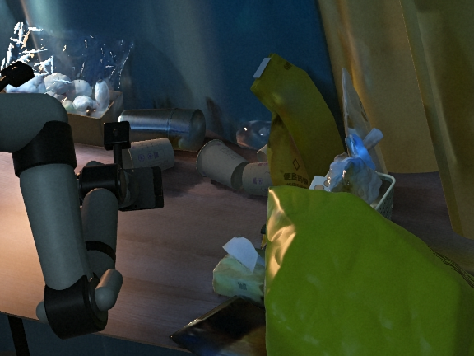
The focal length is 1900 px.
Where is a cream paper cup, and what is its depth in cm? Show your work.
Location: (211, 163)
Edge pixels: (216, 181), (229, 148)
Apparent size = sqrt((229 - 216)**2 + (181 - 148)**2) = 35 px
Actual size ~ 6.3 cm
Distance = focal length * actual size / apparent size = 1900 * 6.3 / 35 = 342.0 cm
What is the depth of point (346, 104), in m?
3.13
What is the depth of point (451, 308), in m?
2.80
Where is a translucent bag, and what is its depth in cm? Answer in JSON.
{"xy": [360, 126], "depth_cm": 315.3}
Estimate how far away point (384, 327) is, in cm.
279.1
